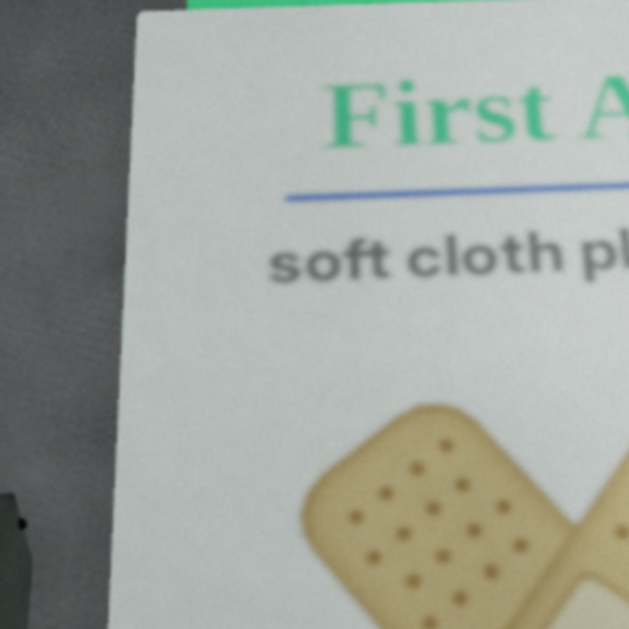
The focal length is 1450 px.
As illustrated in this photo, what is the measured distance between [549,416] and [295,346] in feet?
0.063

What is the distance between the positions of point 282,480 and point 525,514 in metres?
0.017

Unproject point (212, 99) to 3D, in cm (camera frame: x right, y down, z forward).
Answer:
(-0.8, -1.7, 11.7)

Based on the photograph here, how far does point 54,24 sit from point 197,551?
0.230 feet

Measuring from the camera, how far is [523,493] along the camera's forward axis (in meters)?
0.100

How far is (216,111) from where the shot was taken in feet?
0.381

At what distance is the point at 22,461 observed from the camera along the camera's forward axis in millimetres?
129

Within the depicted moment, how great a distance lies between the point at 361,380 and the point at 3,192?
0.170 feet

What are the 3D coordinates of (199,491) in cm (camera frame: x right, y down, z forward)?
(-0.8, 1.2, 10.2)

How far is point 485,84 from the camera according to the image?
116 mm

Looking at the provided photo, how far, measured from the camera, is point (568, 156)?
0.112 m

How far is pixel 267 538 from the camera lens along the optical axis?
3.93 inches

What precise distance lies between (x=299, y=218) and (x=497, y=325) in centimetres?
1.7

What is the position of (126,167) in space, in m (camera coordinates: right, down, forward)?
(-0.018, -0.014, 0.142)

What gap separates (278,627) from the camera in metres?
0.097

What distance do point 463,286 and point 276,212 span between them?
0.051 ft

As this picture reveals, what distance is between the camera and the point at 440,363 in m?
0.105

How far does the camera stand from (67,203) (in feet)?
0.461
